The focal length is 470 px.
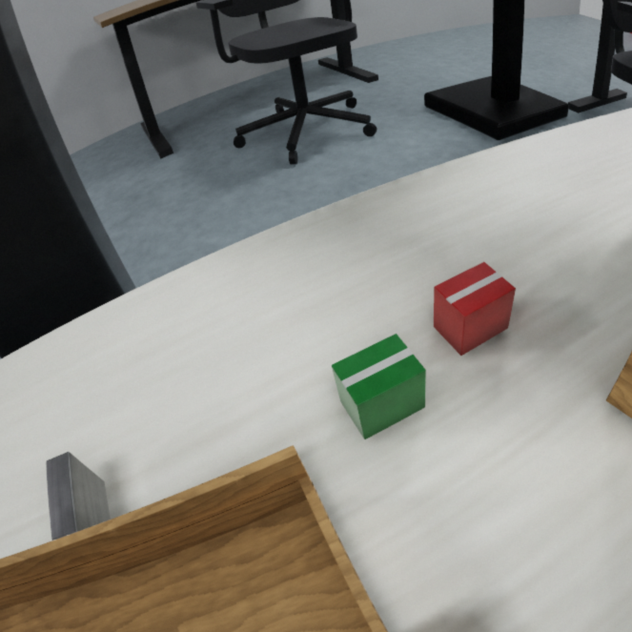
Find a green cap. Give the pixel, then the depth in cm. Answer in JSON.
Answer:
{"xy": [372, 377], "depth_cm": 14.0}

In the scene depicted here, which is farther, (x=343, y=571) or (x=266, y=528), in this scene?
(x=266, y=528)

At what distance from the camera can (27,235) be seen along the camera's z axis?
27.6cm

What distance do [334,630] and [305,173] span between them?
5.807 ft

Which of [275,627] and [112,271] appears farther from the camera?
[112,271]

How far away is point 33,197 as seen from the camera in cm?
26.4

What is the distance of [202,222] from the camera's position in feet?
5.376

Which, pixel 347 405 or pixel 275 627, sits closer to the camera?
pixel 275 627

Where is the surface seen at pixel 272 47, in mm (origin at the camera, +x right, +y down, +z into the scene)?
(-184, -979, 1523)

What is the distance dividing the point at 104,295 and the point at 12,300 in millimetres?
72

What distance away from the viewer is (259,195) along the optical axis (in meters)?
1.694

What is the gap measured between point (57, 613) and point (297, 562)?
0.083 metres

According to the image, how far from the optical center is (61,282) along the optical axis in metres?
0.309

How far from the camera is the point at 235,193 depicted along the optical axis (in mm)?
1741

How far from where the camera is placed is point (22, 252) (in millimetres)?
280

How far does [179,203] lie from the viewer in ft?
5.808

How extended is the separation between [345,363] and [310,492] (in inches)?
1.71

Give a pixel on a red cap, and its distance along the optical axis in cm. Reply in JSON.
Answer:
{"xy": [479, 314], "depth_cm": 15.4}

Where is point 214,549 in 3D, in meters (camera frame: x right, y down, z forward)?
(-0.031, 0.068, 0.125)
